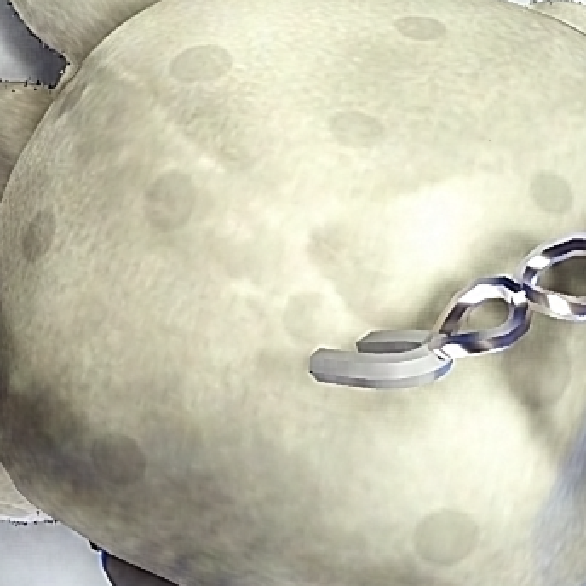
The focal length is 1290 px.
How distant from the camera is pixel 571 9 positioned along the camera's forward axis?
0.13m

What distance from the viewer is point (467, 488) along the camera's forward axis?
8.4cm

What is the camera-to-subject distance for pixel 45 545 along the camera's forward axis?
147mm

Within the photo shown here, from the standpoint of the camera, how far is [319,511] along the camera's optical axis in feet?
0.28

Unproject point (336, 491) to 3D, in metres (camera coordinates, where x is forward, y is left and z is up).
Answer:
(0.084, -0.003, -0.013)

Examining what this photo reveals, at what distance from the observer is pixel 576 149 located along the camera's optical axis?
9.2 cm

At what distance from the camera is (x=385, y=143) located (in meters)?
0.09

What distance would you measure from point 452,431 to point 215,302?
1.7cm

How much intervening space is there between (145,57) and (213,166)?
1.4cm

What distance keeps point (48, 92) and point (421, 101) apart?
51mm

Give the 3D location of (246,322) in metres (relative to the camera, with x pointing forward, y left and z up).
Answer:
(0.084, 0.003, -0.002)

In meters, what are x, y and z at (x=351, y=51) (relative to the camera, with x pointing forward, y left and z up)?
(0.095, -0.004, 0.018)

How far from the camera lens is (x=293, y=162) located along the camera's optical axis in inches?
3.39

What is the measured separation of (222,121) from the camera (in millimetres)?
88

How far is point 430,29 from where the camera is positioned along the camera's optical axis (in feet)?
0.33
